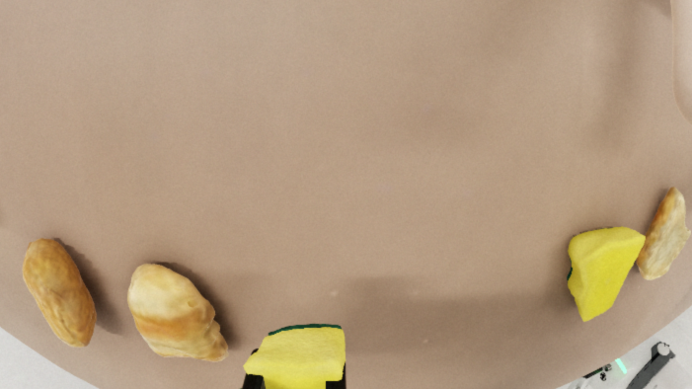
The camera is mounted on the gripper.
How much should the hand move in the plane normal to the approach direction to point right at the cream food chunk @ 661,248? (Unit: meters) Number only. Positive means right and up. [+0.287, -0.011]
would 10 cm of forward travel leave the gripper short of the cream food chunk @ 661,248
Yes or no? No
